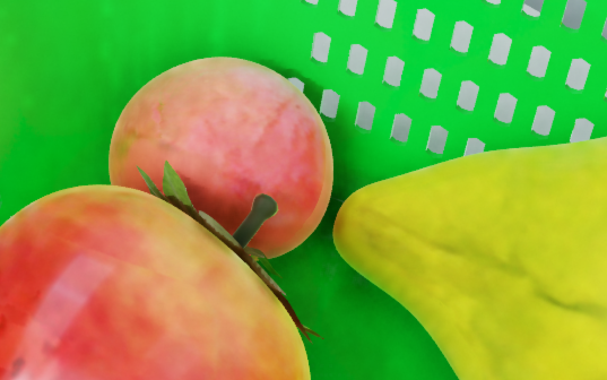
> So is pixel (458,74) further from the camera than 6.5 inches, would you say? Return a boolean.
true
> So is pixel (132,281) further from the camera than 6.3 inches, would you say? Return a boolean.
true
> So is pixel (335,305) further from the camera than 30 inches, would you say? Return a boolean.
false
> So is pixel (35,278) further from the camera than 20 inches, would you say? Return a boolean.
false
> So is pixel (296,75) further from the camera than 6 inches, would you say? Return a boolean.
true
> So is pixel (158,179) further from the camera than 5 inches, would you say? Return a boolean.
true
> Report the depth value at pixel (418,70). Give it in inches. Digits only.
12.7
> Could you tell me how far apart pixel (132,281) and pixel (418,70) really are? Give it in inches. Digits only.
3.3
